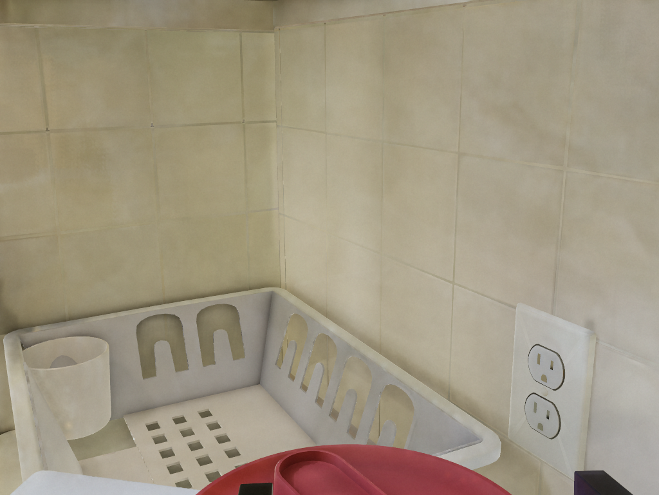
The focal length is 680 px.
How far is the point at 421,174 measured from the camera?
23.74 inches

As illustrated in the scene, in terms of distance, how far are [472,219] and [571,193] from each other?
105mm

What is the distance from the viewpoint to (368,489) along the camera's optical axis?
217 mm

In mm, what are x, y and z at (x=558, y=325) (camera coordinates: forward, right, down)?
(477, 161, 54)

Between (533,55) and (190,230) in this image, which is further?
(190,230)

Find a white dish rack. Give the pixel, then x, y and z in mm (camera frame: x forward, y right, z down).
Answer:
[63,376], at (676, -265, 128)

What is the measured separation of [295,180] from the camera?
82.4 centimetres

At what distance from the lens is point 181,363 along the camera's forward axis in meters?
0.858

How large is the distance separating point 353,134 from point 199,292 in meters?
0.297

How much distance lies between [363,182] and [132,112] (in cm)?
27.8

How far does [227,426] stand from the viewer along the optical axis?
2.463ft

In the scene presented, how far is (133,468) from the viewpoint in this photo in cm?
67.3

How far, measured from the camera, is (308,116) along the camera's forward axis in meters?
0.774

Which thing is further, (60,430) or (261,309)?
(261,309)

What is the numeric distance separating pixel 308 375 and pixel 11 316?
35.4 cm

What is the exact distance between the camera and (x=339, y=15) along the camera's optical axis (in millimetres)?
696

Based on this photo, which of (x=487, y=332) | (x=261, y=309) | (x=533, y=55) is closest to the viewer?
(x=533, y=55)

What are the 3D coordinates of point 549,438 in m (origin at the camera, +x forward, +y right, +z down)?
(0.500, 0.162, 0.140)
